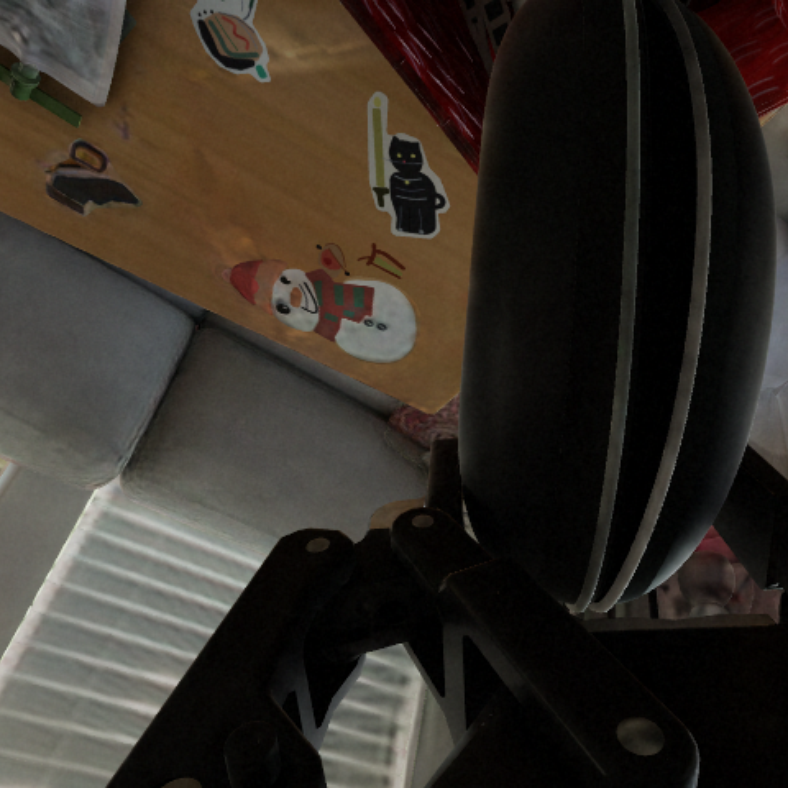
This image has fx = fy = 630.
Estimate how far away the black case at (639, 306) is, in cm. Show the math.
Physical size ≈ 5.9 cm
Edges: (468, 292), (772, 318)
Apparent size = √((772 - 468)² + (318 - 292)²) = 305 px
Distance = focal length · physical size / apparent size = 630 · 5.9 / 305 = 12.2 cm
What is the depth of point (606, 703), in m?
0.069
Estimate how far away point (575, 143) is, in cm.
11.7
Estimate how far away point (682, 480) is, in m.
0.116
